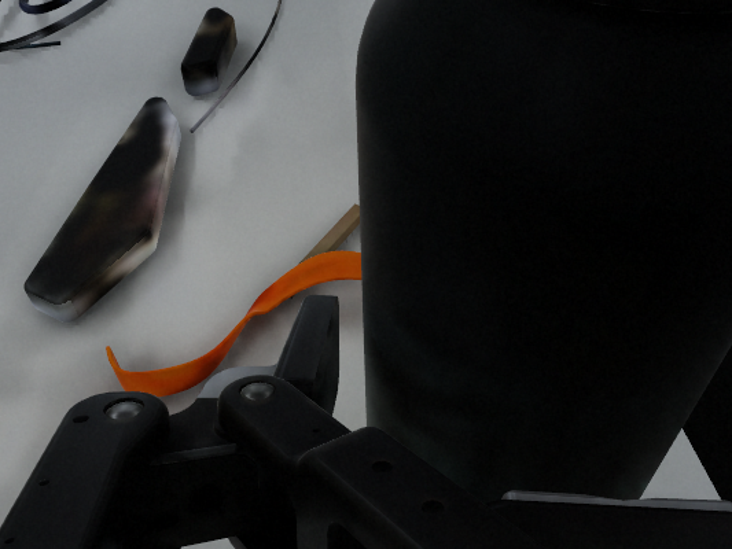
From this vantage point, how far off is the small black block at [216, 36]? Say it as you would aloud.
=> four hundred forty-six millimetres
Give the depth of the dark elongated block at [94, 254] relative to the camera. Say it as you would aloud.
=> three hundred thirty-seven millimetres
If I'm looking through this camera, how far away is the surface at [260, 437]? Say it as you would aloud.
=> one hundred one millimetres
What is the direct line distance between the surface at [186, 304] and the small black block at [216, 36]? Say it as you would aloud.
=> one hundred ninety millimetres
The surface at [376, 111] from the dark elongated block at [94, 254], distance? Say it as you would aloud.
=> two hundred sixty-two millimetres
